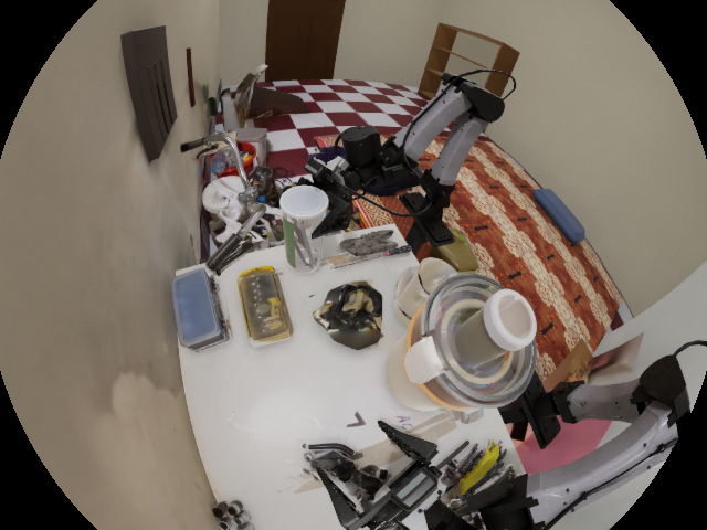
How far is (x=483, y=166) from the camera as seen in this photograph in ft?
5.722

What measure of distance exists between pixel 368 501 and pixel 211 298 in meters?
0.479

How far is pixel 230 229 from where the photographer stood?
2.437ft

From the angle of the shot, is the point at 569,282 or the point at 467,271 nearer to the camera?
the point at 467,271

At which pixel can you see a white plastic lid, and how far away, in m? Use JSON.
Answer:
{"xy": [309, 208], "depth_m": 0.432}

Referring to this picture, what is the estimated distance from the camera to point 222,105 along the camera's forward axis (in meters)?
1.095

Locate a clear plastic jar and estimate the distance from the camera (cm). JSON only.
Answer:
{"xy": [309, 250], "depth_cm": 49.9}

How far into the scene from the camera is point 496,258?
1144 mm

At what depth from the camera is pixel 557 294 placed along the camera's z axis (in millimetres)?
1089

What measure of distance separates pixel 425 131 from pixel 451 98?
89 millimetres

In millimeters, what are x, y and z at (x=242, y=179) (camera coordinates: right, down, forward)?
(-356, -274, 731)

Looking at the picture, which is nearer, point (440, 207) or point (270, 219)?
point (440, 207)

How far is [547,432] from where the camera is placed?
38.3 cm

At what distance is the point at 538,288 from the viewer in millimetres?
1083

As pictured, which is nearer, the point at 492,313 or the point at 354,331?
the point at 492,313

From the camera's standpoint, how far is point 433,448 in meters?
0.221

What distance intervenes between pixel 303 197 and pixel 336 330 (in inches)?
10.07

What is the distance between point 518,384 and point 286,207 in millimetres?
453

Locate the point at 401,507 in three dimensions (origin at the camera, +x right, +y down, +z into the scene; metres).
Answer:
(0.040, 0.203, 0.141)
